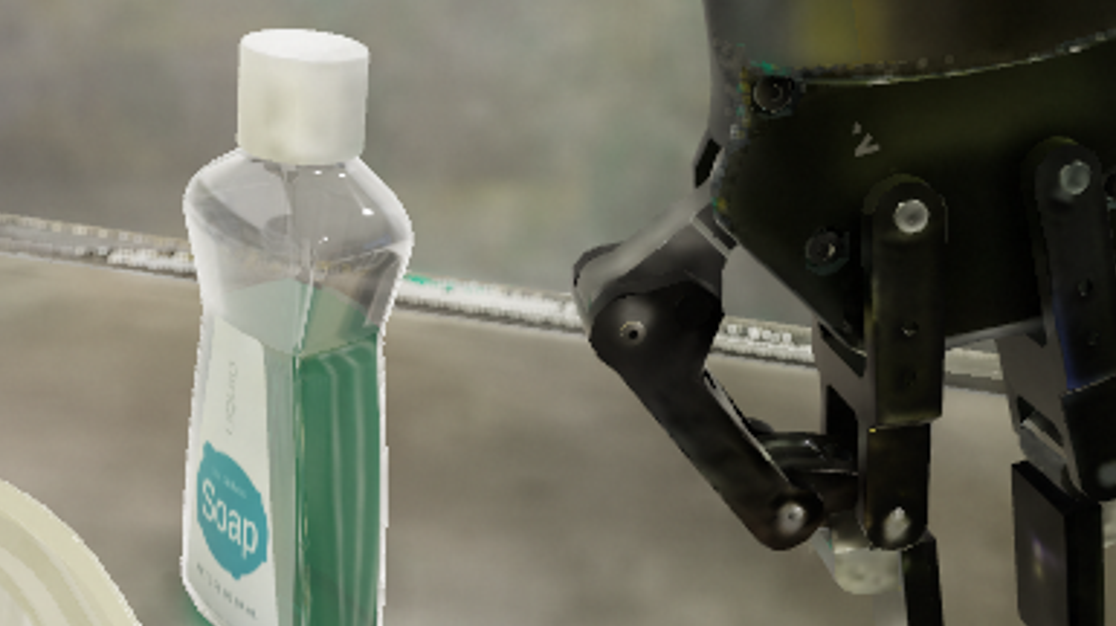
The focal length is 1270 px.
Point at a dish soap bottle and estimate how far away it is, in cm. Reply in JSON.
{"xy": [265, 441], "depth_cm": 24.2}
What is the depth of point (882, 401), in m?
0.210
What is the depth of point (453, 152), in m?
0.402
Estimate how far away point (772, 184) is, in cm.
20.2
